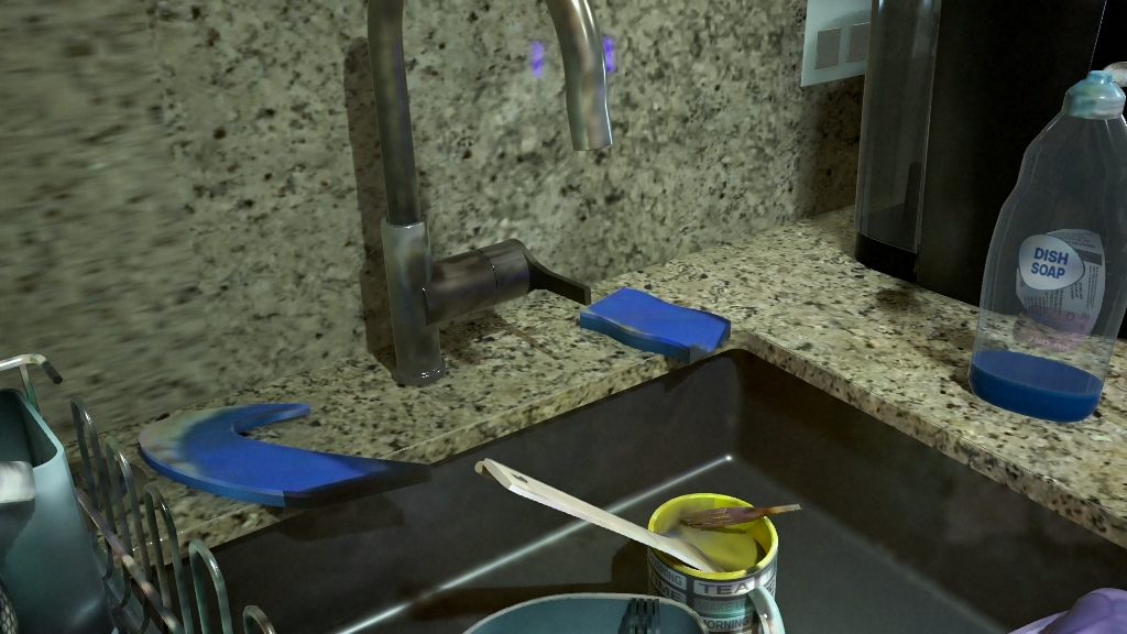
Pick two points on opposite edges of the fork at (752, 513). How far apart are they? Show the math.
Real span ≈ 9.1 cm
Opposite edges: (684, 520), (803, 509)
Apparent span = √((803 − 684)² + (520 − 509)²) = 120 px
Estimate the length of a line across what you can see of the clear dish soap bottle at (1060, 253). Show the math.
Real span ≈ 20.9 cm
Opposite edges: (1034, 418), (1083, 117)
Apparent span = √((1083 − 1034)² + (418 − 117)²) = 305 px
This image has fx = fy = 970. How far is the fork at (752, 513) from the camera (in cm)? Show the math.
Distance = focal length × real span ÷ apparent span = 970 × 9.1 ÷ 120 = 73.6 cm
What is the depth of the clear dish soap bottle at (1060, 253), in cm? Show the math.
Distance = focal length × real span ÷ apparent span = 970 × 20.9 ÷ 305 = 66.5 cm
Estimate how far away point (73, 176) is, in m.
0.624
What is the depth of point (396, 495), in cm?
69.1
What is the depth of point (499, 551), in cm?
77.0
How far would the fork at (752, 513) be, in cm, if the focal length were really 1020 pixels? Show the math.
Distance = focal length × real span ÷ apparent span = 1020 × 9.1 ÷ 120 = 77.3 cm
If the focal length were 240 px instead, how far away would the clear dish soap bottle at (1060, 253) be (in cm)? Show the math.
Distance = focal length × real span ÷ apparent span = 240 × 20.9 ÷ 305 = 16.4 cm
